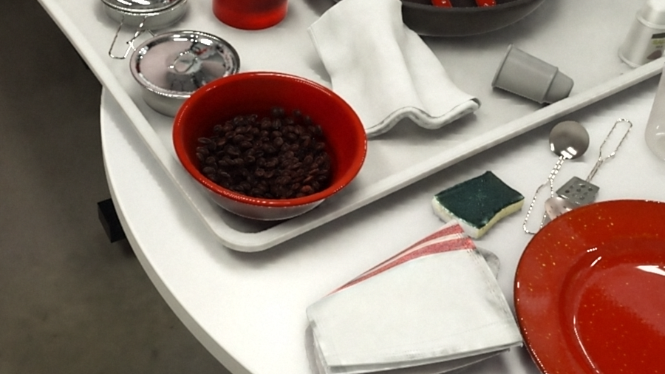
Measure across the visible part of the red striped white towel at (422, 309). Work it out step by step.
Physical size ≈ 15.2 cm
Edge pixels: (307, 357), (496, 279)
Apparent size = √((496 − 307)² + (357 − 279)²) = 204 px
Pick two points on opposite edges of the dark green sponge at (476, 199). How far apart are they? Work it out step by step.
Physical size ≈ 4.6 cm
Edge pixels: (463, 181), (493, 223)
Apparent size = √((493 − 463)² + (223 − 181)²) = 52 px
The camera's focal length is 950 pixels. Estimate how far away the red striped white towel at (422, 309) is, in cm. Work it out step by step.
Distance from the camera = focal length × physical size ÷ apparent size = 950 × 15.2 ÷ 204 = 70.8 cm
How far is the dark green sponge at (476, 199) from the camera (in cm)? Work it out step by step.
Distance from the camera = focal length × physical size ÷ apparent size = 950 × 4.6 ÷ 52 = 84.0 cm
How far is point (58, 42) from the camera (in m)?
2.148
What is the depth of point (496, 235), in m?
0.804
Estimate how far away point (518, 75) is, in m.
0.910
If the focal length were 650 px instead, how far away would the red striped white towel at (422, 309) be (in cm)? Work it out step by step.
Distance from the camera = focal length × physical size ÷ apparent size = 650 × 15.2 ÷ 204 = 48.4 cm
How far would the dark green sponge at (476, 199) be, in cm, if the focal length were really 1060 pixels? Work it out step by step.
Distance from the camera = focal length × physical size ÷ apparent size = 1060 × 4.6 ÷ 52 = 93.8 cm
